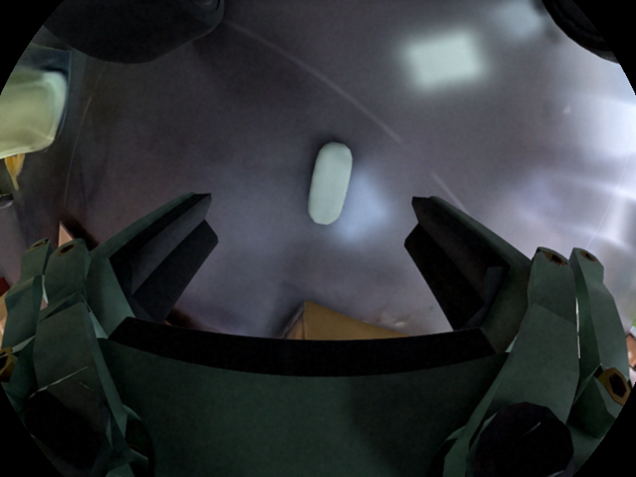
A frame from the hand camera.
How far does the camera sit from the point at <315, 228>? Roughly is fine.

18 cm

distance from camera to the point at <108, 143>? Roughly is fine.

14 cm

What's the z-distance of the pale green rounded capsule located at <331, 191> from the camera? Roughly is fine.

16 cm

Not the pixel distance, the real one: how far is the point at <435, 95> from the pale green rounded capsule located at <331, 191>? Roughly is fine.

11 cm

